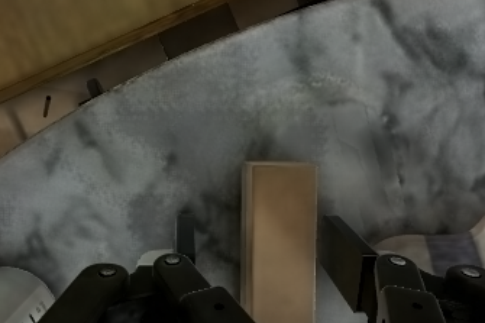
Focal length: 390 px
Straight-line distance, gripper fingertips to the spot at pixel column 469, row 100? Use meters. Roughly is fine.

0.11

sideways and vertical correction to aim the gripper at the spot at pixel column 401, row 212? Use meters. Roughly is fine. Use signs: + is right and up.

[+0.07, +0.00]

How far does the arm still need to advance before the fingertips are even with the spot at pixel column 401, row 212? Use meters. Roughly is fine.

0.01

